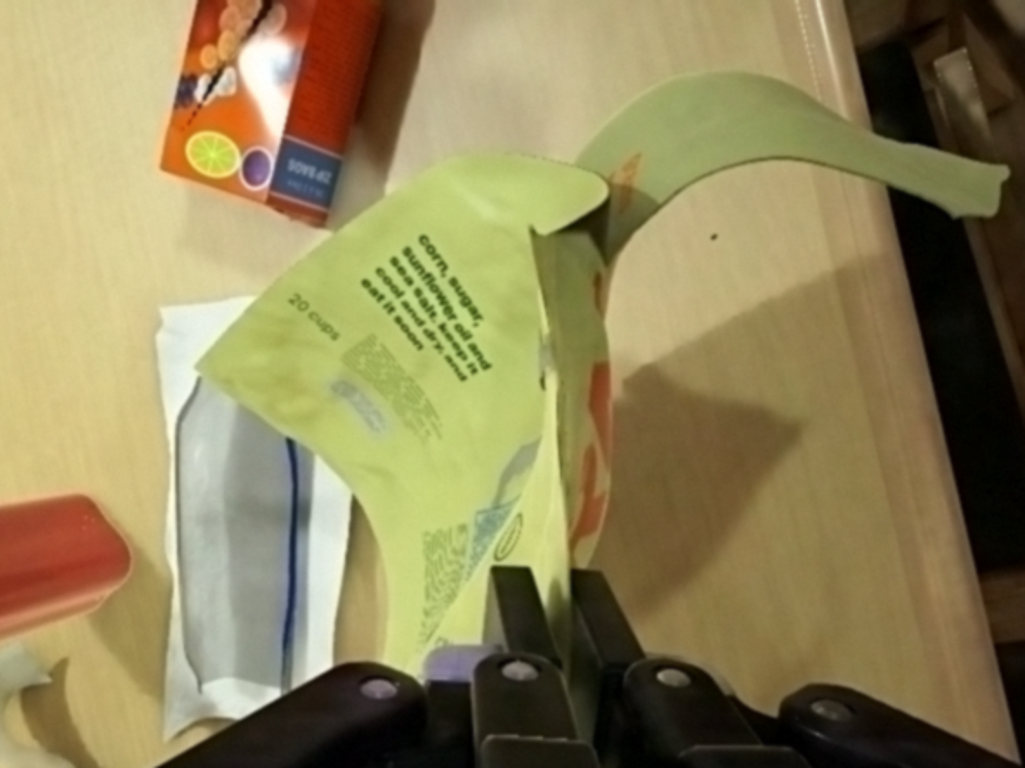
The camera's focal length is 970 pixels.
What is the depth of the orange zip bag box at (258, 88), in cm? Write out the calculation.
Real size: about 9.4 cm
Opposite edges: (182, 68), (355, 114)
Size in the image = sqrt((355 - 182)^2 + (114 - 68)^2) = 179 px
Distance = focal length * real size / size in the image = 970 * 9.4 / 179 = 50.9 cm
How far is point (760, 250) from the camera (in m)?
0.445
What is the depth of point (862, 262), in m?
0.426
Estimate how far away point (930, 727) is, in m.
0.117
